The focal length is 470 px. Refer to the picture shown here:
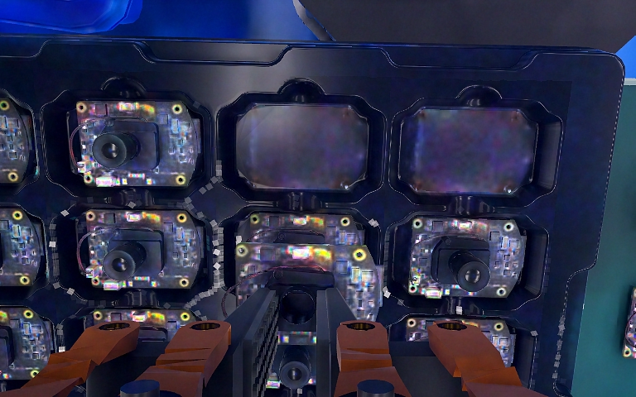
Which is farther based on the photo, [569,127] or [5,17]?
[5,17]

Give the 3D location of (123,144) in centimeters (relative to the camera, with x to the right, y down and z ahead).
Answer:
(-8.0, -2.2, 19.3)

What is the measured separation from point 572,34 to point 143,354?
2.033 feet

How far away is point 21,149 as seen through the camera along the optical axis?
0.714ft

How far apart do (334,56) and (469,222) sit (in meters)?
0.098

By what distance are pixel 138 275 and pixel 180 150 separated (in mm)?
63

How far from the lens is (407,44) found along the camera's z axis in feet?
0.709

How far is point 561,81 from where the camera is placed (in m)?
0.203

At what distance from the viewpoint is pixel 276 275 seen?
0.549 ft

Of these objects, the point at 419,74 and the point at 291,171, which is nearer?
the point at 419,74

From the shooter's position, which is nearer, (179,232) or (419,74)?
(419,74)

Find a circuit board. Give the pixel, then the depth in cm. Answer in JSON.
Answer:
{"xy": [432, 271], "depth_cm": 22.5}

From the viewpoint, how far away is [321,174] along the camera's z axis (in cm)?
22.4

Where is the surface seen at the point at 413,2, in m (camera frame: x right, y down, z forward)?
(0.112, -0.231, 0.554)

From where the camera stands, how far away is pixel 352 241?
8.90 inches

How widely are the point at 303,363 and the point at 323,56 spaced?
0.137m

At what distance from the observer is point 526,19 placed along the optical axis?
1.829 feet

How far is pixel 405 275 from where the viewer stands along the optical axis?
234mm
